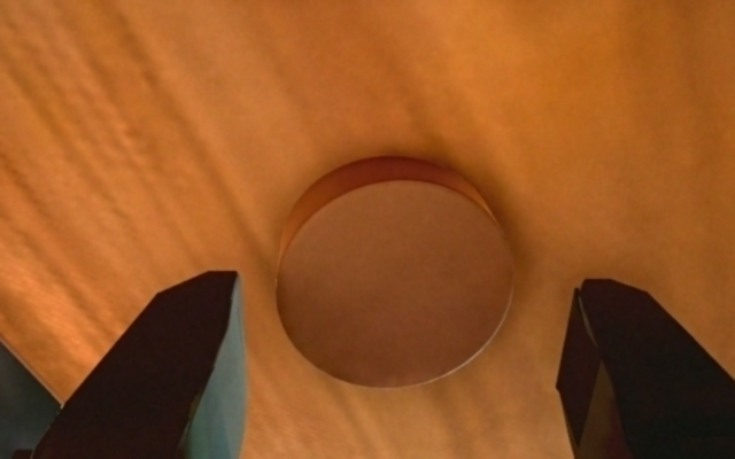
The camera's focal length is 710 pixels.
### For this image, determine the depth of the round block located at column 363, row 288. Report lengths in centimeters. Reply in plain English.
The estimated depth of the round block located at column 363, row 288 from the camera is 11.9 cm.

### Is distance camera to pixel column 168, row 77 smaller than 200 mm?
Yes

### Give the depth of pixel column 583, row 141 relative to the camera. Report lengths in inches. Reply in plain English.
Pixel column 583, row 141 has a depth from the camera of 4.8 in.

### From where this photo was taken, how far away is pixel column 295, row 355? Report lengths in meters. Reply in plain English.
Relative to the camera, pixel column 295, row 355 sits at a depth of 0.149 m.

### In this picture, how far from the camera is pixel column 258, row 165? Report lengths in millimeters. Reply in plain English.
The camera sees pixel column 258, row 165 at a depth of 124 mm.

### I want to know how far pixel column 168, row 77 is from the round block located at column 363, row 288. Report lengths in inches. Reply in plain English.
The segment joining pixel column 168, row 77 and the round block located at column 363, row 288 has a length of 1.8 in.

